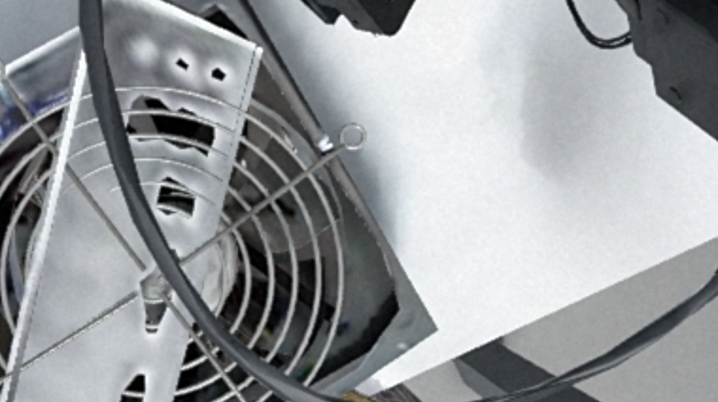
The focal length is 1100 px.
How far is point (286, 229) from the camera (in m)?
0.34
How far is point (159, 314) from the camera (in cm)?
34.5
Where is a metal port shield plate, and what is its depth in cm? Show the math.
Position in the image: (59, 399)
Opposite edges: (24, 286), (177, 319)
Apparent size = √((177 - 24)² + (319 - 286)²) = 157 px
Actual size ≈ 4.6 cm
Depth = focal length · actual size / apparent size = 1100 · 4.6 / 157 = 32.2 cm
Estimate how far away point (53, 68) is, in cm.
32.6
